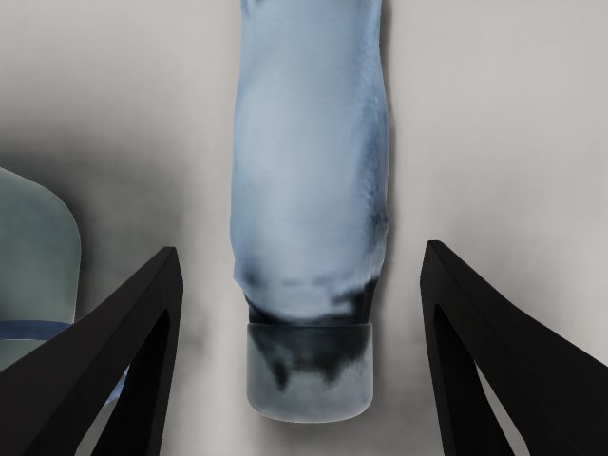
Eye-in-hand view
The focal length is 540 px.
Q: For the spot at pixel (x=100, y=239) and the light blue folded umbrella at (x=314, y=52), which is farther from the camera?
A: The spot at pixel (x=100, y=239).
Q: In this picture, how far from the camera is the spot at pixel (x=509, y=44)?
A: 22.8 cm.
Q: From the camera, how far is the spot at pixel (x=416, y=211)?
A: 22.5 cm.
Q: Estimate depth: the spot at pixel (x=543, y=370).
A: 7.6 cm.
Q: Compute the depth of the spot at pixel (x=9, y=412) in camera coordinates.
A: 7.1 cm.
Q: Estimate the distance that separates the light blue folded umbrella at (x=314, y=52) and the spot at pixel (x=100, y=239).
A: 12.2 cm.
